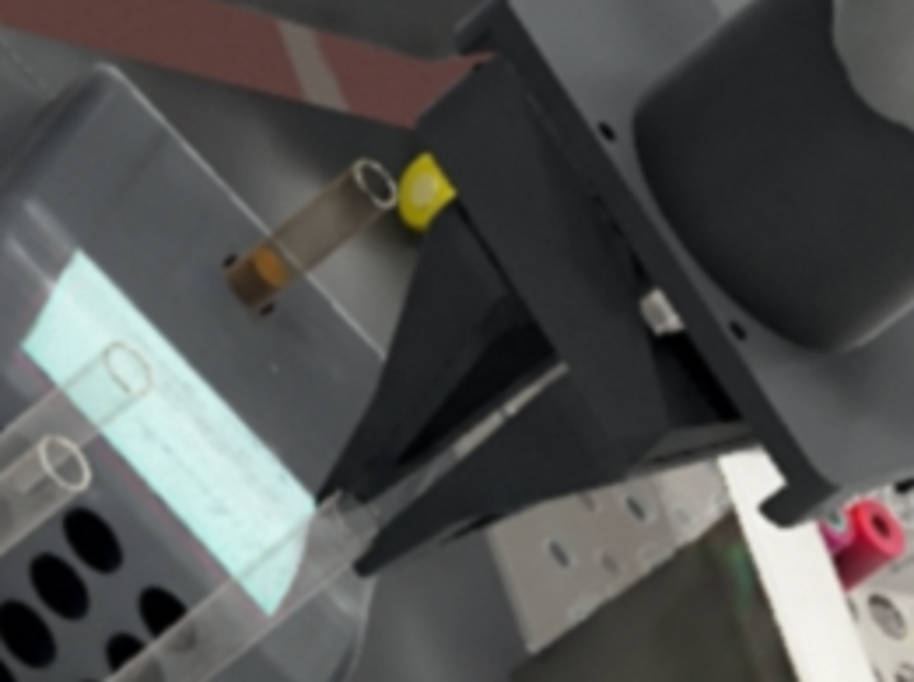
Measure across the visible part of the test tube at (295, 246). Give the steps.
Physical span ≈ 4.2 cm
Edge pixels: (234, 296), (386, 174)
Span in the image = √((386 - 234)² + (296 - 174)²) = 195 px
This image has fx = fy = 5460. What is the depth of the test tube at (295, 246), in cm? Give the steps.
Distance from the camera = focal length × physical span / span in the image = 5460 × 4.2 / 195 = 117.6 cm
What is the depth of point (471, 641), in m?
1.283
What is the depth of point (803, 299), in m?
0.895
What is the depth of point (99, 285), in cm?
110.7
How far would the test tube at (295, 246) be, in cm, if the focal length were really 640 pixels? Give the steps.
Distance from the camera = focal length × physical span / span in the image = 640 × 4.2 / 195 = 13.8 cm
